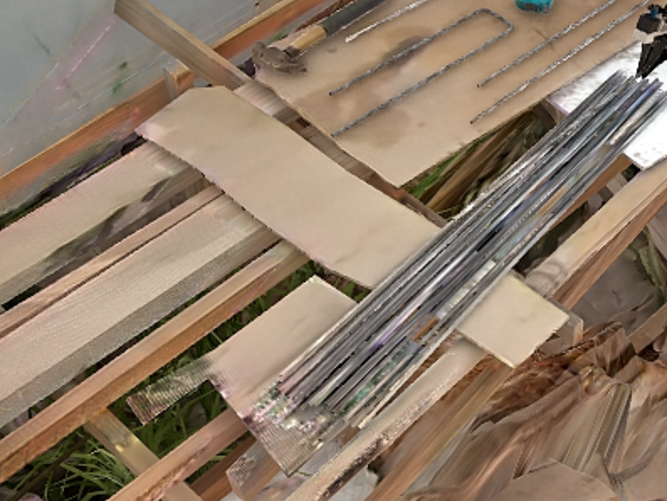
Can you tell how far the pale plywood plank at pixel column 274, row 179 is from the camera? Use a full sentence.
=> The camera sees the pale plywood plank at pixel column 274, row 179 at a depth of 2.39 meters.
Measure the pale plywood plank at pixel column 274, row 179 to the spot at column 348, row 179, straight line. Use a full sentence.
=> The 3D distance between the pale plywood plank at pixel column 274, row 179 and the spot at column 348, row 179 comes to 0.14 meters.
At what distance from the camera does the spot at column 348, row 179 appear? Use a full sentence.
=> The camera is separated from the spot at column 348, row 179 by 2.37 meters.
